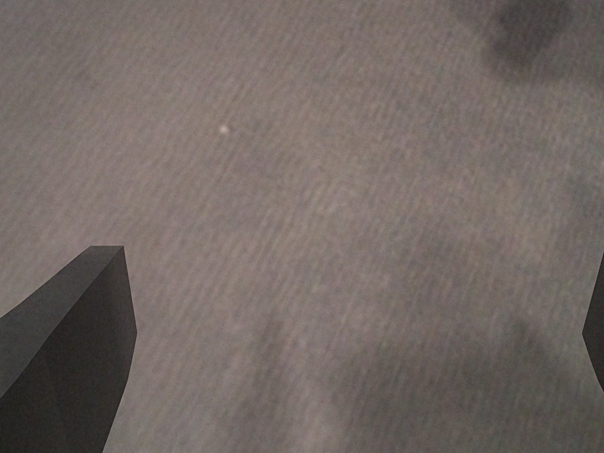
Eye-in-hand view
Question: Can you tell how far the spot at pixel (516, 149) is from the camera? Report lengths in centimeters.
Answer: 31.4 centimetres

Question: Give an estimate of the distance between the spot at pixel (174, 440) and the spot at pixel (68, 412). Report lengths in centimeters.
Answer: 15.6 centimetres

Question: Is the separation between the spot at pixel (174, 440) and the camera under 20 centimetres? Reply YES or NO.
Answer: NO

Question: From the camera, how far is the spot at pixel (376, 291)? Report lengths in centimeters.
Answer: 27.9 centimetres

